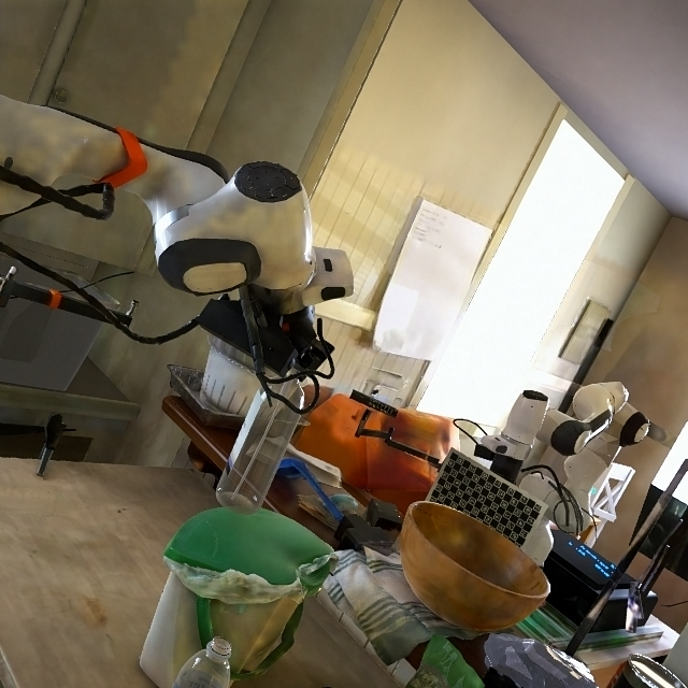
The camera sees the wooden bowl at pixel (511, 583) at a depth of 1.3 m.
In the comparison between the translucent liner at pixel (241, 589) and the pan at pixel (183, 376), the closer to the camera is the translucent liner.
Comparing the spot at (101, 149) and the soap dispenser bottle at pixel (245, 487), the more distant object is the soap dispenser bottle at pixel (245, 487).
